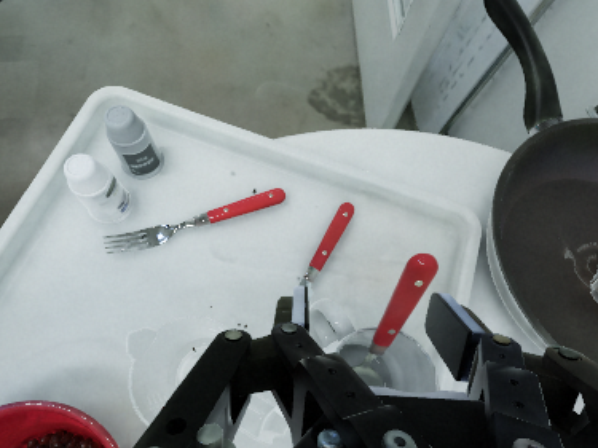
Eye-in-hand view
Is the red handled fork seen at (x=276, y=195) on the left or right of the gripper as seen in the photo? left
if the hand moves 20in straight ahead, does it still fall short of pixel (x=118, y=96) no
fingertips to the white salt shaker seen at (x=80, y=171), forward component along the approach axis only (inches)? 6.1in
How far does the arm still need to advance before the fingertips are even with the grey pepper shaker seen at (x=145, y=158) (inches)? 8.6in
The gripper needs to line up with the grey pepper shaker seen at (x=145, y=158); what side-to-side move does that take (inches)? 7.5in left
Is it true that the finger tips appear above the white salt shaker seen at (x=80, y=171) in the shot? no
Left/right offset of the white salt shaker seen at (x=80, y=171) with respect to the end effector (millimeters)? 221mm left
